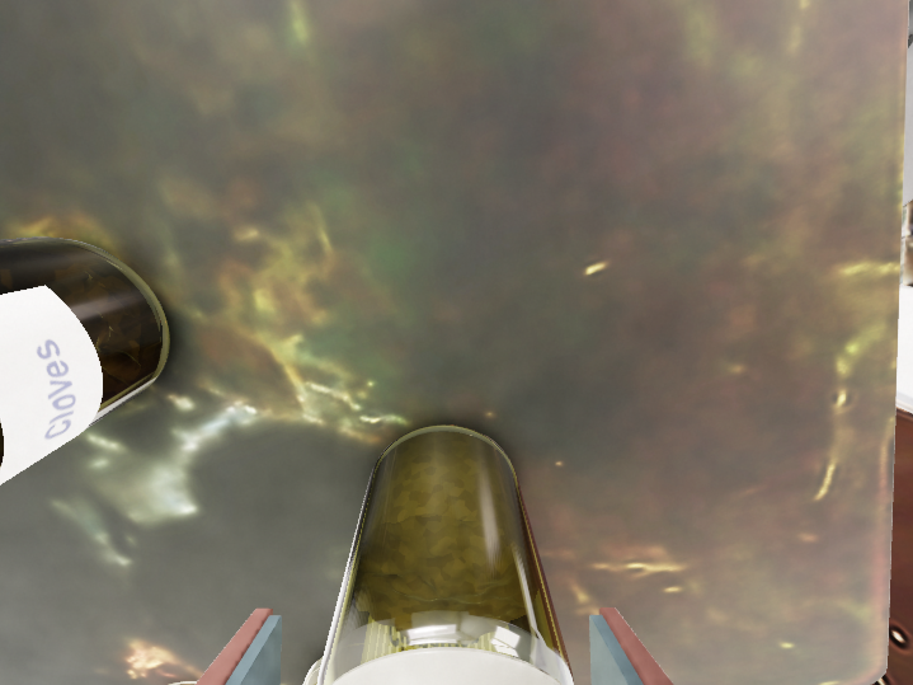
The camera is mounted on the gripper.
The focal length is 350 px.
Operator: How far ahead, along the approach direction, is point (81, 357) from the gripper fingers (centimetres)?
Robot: Approximately 1.2 cm.
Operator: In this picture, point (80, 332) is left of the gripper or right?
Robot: Left!
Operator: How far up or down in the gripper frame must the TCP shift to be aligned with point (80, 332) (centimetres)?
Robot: The gripper's vertical error to point (80, 332), expressed in its own frame, is 8.1 cm up.
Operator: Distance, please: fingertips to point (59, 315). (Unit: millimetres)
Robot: About 150 mm from point (59, 315).
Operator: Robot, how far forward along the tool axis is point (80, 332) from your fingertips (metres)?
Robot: Approx. 0.013 m.
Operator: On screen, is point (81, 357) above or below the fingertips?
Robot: Point (81, 357) appears above the fingertips in the picture.
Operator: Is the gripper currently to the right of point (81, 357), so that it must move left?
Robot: yes
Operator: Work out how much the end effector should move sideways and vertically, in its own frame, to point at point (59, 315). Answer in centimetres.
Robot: The gripper should go 12.3 cm to the left and 8.6 cm up.
